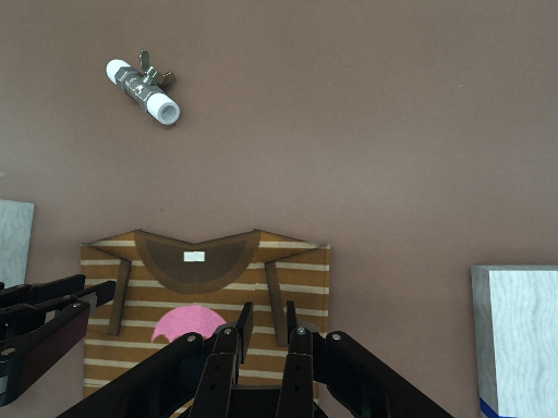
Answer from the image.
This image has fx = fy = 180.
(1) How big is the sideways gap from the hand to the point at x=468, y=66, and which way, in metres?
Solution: 0.225 metres to the right
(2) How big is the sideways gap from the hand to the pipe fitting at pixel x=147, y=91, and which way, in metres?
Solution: 0.150 metres to the left
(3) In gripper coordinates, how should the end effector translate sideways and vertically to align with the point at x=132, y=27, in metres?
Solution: 0.204 metres to the left / 0.348 metres up
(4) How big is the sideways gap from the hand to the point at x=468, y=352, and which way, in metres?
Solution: 0.215 metres to the right
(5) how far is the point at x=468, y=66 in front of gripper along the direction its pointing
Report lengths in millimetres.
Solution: roughly 58 millimetres
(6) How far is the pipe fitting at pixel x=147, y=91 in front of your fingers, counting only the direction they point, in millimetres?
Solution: roughly 60 millimetres
